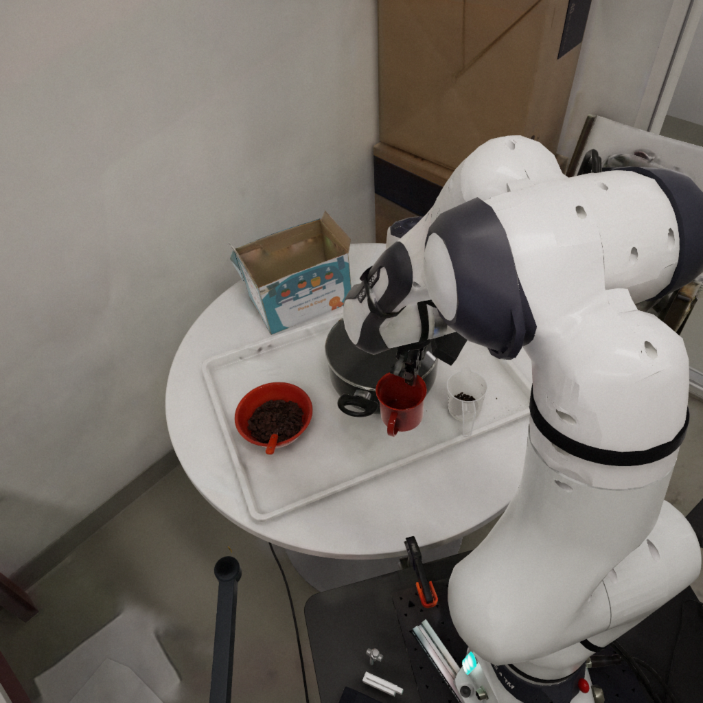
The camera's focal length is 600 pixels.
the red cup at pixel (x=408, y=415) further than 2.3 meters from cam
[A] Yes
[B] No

[B]

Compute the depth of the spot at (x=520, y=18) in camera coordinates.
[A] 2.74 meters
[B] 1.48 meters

[B]

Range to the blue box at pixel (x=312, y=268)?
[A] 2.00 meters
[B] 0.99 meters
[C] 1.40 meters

[C]

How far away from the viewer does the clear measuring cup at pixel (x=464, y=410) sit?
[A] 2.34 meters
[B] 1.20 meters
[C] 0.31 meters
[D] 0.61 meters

[B]

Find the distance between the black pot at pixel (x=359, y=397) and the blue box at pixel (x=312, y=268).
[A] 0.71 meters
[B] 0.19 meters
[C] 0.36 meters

[C]

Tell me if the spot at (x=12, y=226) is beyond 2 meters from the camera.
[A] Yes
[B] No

[B]

